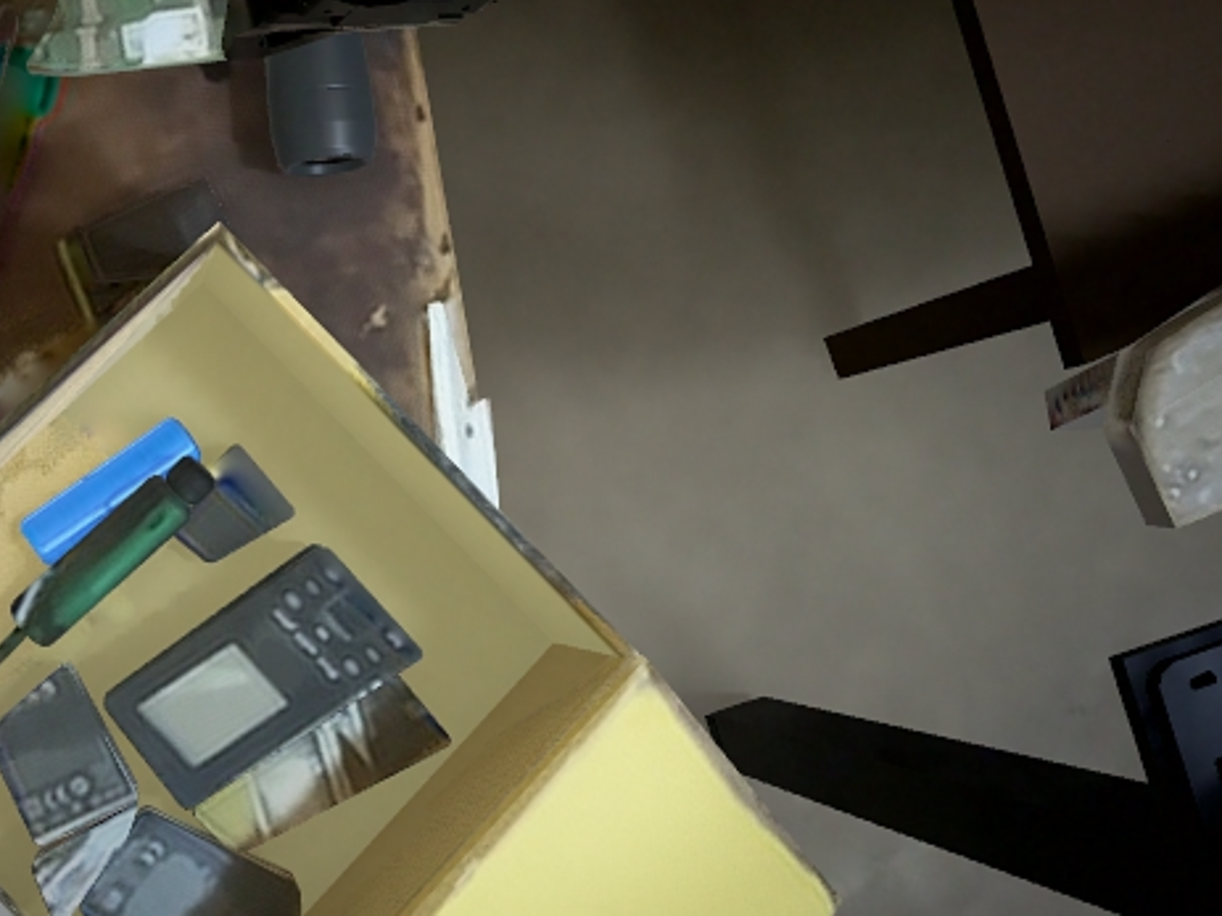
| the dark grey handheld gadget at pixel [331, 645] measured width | 49 mm |
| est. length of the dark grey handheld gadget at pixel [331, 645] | 93 mm |
